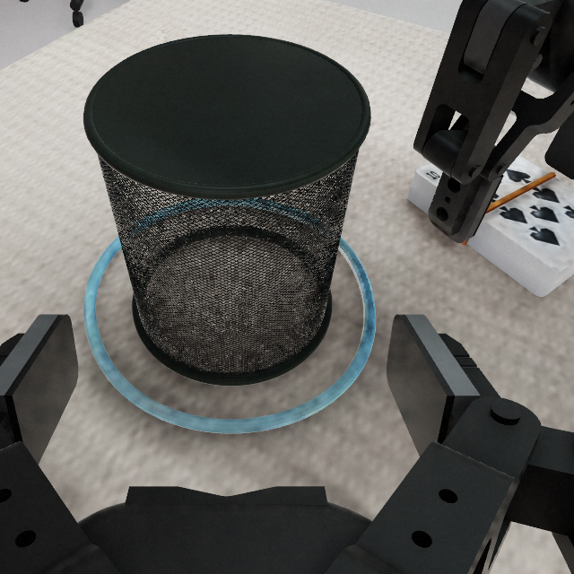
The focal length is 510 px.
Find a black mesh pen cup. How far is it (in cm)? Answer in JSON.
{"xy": [239, 105], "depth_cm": 15.1}
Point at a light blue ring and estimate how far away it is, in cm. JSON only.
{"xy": [355, 265], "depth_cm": 23.7}
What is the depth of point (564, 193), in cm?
24.9
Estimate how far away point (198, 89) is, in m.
0.16
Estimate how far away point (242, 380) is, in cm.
20.1
